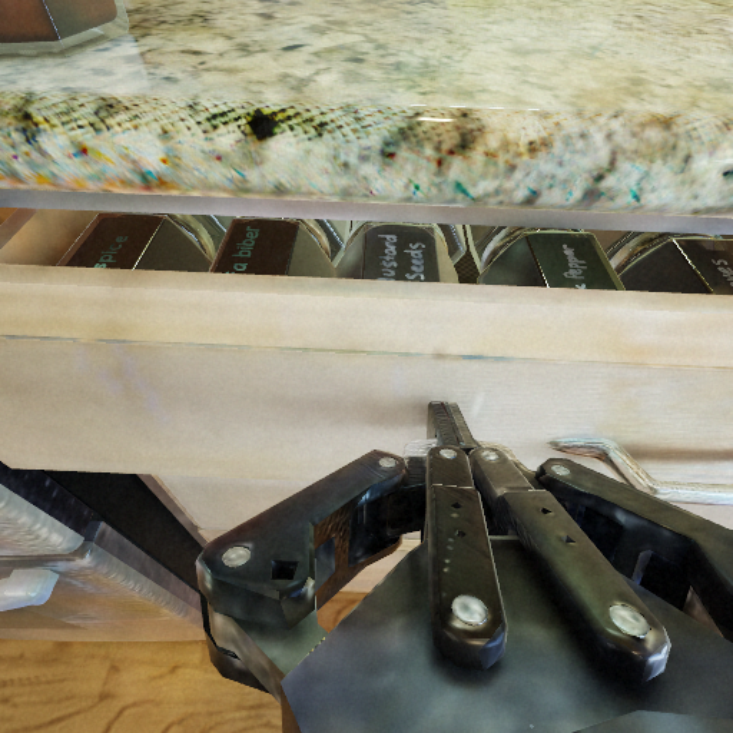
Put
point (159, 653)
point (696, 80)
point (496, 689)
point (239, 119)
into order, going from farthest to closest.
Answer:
point (159, 653), point (696, 80), point (239, 119), point (496, 689)

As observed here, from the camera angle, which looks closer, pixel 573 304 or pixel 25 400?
pixel 573 304

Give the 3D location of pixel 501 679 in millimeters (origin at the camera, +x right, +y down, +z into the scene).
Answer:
(21, 47, 64)

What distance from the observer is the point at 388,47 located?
0.578 feet

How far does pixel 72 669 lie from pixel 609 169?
109.6 centimetres

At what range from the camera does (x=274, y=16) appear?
0.674 feet

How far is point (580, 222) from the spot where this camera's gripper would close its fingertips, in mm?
120

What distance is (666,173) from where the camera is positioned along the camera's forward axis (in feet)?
0.46

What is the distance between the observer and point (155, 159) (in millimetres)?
143

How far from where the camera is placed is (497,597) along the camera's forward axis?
0.07 m

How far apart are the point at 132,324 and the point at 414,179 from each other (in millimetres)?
108

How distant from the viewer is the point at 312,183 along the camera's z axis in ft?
0.48

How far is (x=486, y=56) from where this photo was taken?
0.17 m

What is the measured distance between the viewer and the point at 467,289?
5.54 inches

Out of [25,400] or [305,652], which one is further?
[25,400]

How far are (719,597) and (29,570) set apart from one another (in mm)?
490

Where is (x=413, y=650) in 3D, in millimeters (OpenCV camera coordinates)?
(7, 46, 68)

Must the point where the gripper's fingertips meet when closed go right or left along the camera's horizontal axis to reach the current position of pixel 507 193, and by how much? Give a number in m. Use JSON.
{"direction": "right", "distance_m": 0.019}

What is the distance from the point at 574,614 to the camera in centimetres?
7.2

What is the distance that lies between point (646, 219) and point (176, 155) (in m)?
0.20

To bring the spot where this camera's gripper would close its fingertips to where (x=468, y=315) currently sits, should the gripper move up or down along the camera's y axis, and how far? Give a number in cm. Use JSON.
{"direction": "up", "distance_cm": 4.0}

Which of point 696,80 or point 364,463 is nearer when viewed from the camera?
point 364,463

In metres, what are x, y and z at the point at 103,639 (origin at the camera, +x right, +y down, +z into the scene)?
(-0.449, 0.466, 0.721)

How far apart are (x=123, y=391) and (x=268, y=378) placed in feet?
0.20

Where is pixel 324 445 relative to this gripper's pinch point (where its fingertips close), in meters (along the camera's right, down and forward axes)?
(-0.050, 0.014, 0.027)

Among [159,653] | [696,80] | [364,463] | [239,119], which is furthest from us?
[159,653]

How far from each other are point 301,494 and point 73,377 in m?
0.12
